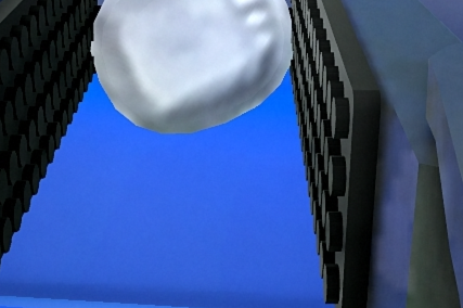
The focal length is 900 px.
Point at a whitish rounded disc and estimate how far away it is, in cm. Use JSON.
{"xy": [224, 56], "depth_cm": 13.7}
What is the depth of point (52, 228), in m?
0.216
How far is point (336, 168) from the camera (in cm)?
6.8
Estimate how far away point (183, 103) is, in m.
0.137
